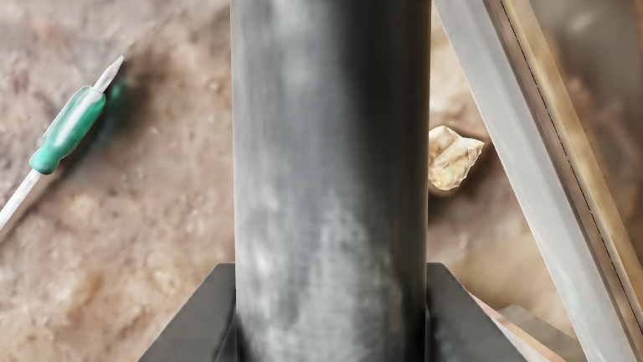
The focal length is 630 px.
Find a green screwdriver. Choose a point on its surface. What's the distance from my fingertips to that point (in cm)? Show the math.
Where the fingertips would meet: pixel (315, 285), depth ~ 10.2 cm
Green screwdriver: pixel (56, 137), depth ~ 37.9 cm
Ahead = object depth - fingertip depth = 37.9 - 10.2 = 27.7 cm
Right of the fingertips ~ -15.8 cm
Down from the fingertips ~ -4.3 cm
Total distance = sqrt(ahead**2 + right**2 + down**2) = sqrt(27.7**2 + (-15.8)**2 + (-4.3)**2) = 32.2 cm
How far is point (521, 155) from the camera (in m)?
0.161
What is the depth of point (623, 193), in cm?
13.2
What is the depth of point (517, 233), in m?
0.413
